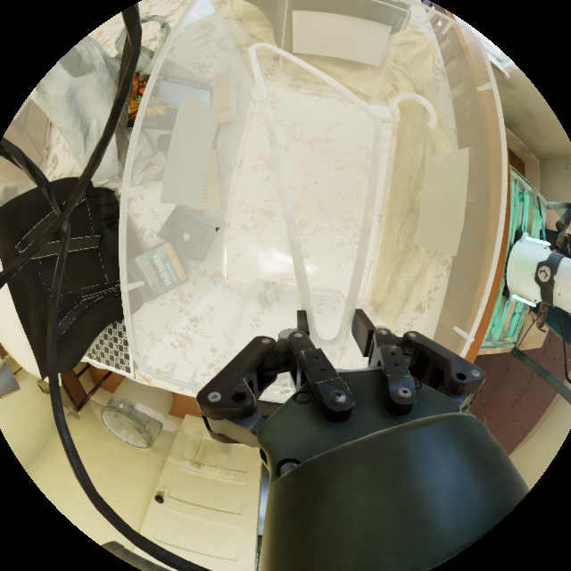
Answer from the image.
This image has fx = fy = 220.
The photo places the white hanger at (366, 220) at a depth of 6 inches.
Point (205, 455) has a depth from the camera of 49 inches.
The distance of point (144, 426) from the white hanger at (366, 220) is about 62 inches.
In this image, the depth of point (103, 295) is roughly 15 inches.
